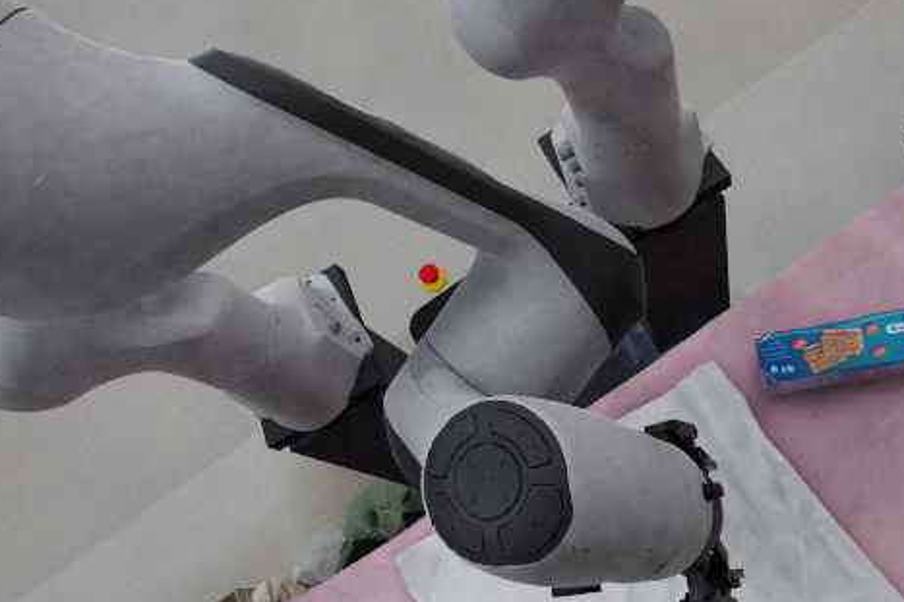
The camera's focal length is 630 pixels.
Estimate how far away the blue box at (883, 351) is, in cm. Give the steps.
Actual size ≈ 6.2 cm
Edge pixels: (877, 313), (888, 375)
Size in pixels = √((888 − 877)² + (375 − 313)²) = 63 px
Distance from the camera = focal length × actual size ÷ size in pixels = 630 × 6.2 ÷ 63 = 62.0 cm
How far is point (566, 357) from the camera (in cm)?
33.3
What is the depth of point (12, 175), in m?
0.198
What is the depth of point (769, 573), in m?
0.596
